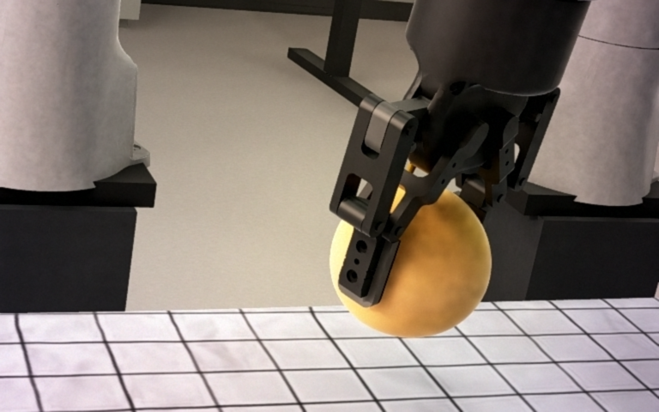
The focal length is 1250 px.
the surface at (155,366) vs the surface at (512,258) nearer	The surface at (155,366).
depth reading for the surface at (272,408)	697mm.
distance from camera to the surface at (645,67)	1083mm.
